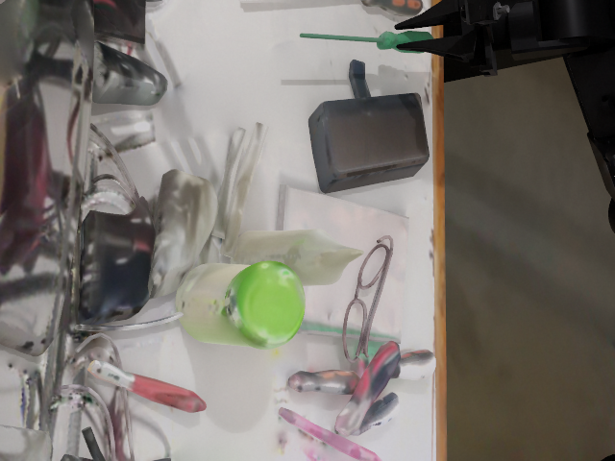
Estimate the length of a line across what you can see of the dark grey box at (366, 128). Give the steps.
Actual size ≈ 13.8 cm
Edge pixels: (353, 59), (377, 183)
Size in pixels = √((377 − 353)² + (183 − 59)²) = 126 px
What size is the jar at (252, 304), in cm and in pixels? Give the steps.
Actual size ≈ 12.1 cm
Edge pixels: (176, 304), (305, 304)
Size in pixels = 305 − 176 = 129 px
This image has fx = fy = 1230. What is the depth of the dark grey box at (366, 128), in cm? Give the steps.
Depth = focal length × actual size ÷ size in pixels = 1230 × 13.8 ÷ 126 = 134.7 cm
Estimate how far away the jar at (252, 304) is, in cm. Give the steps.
Depth = focal length × actual size ÷ size in pixels = 1230 × 12.1 ÷ 129 = 115.4 cm
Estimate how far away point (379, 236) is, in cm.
134.8
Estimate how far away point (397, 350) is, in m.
1.305
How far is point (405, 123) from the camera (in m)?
1.378
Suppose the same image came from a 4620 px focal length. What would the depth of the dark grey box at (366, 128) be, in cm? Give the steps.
Depth = focal length × actual size ÷ size in pixels = 4620 × 13.8 ÷ 126 = 506.0 cm
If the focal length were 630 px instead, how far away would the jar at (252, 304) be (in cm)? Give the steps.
Depth = focal length × actual size ÷ size in pixels = 630 × 12.1 ÷ 129 = 59.1 cm
